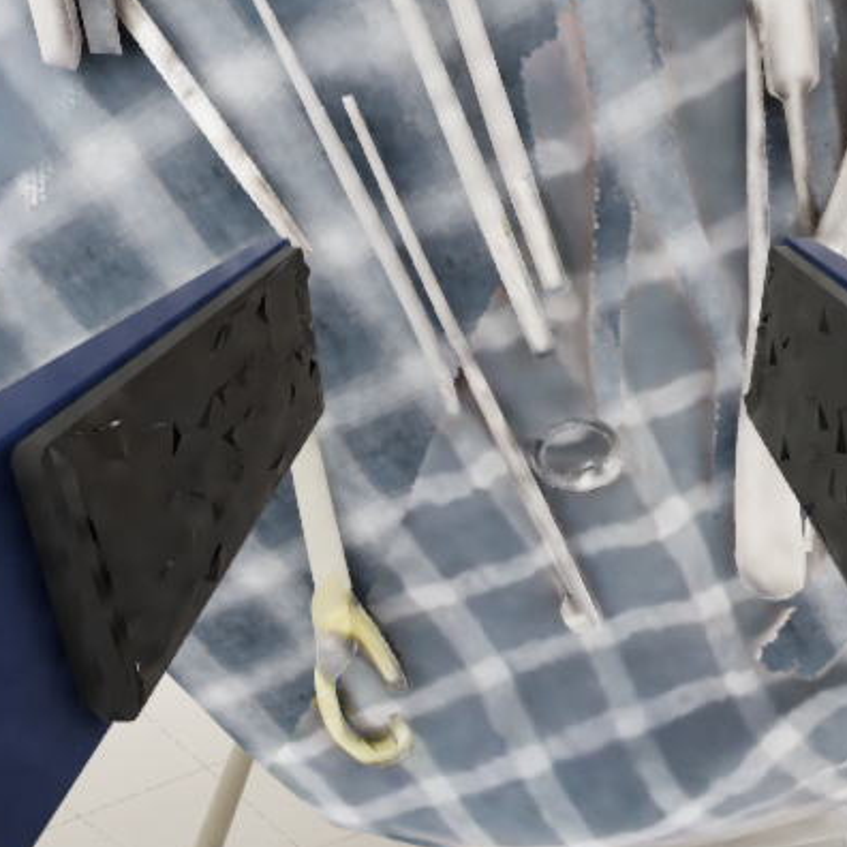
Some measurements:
[request] Which way should I jog the tool to line it up with the yellow handled scissors at 330,595, left or right?
[reply] left
[request] Which way should I jog the tool to line it up with point 775,617, left or right?
[reply] right
[request] Which way should I jog the tool to line it up with point 822,84, left or right?
[reply] right
[request] Which way should I jog the tool to line it up with point 475,356, left or right?
[reply] left
[request] how far forward must the claw go to be level with the yellow handled scissors at 330,595
A rough figure will do.
[reply] 3 inches
